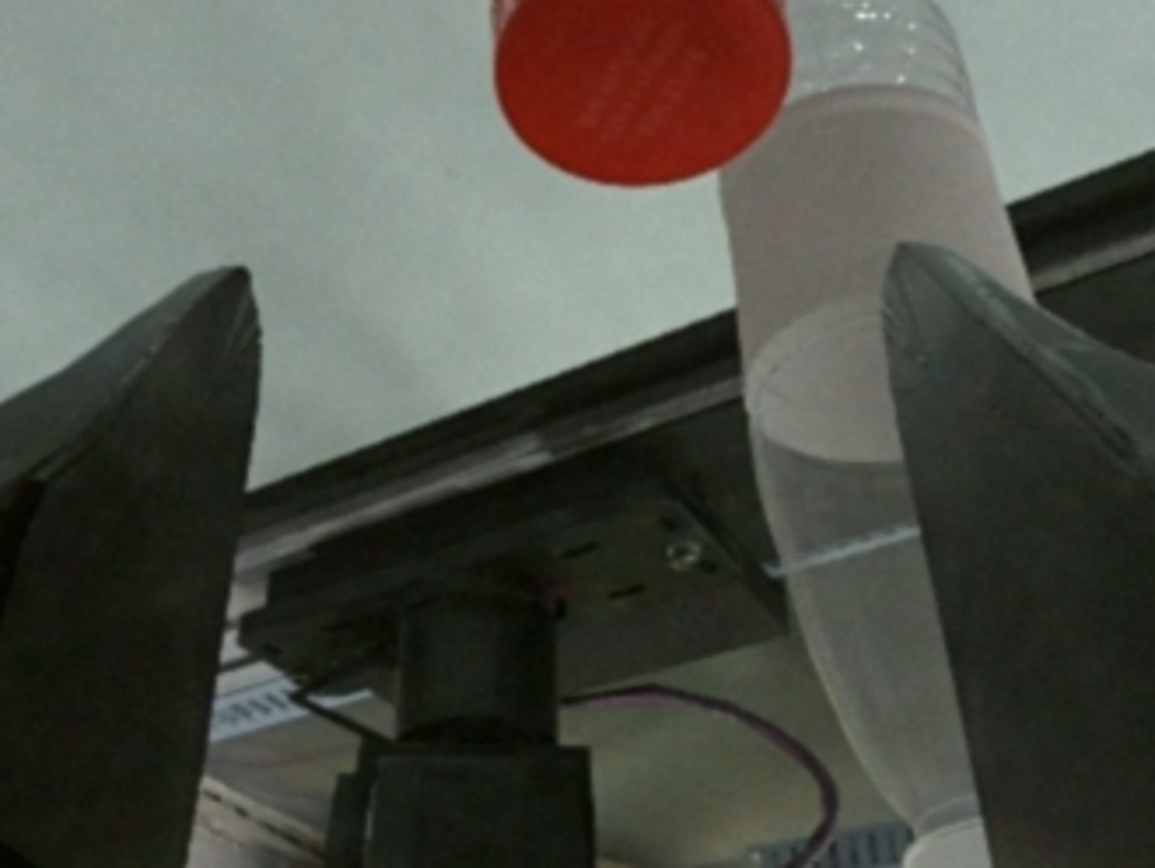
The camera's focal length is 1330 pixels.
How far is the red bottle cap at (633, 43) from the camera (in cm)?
17.1
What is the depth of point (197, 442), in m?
0.132
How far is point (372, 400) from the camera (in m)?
0.469
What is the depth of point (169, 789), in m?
0.122
